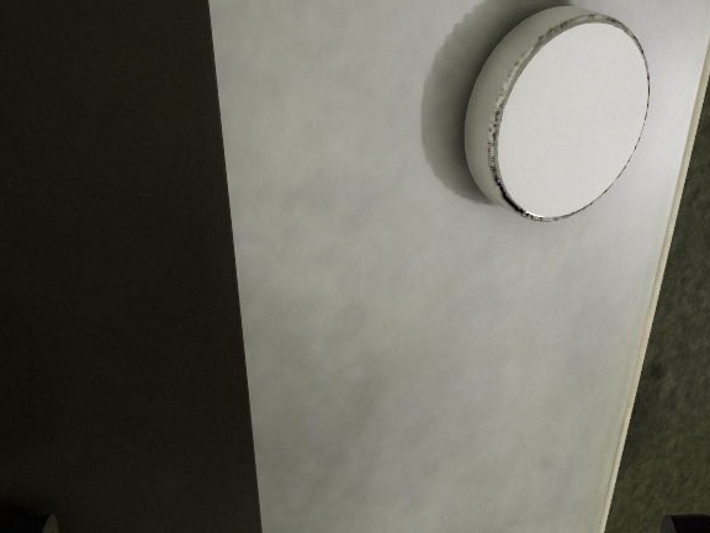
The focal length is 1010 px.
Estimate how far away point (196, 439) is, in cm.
15.3
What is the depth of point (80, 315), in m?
0.135
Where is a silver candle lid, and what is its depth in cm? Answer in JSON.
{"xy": [550, 121], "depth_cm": 29.2}
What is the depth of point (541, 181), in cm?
30.0
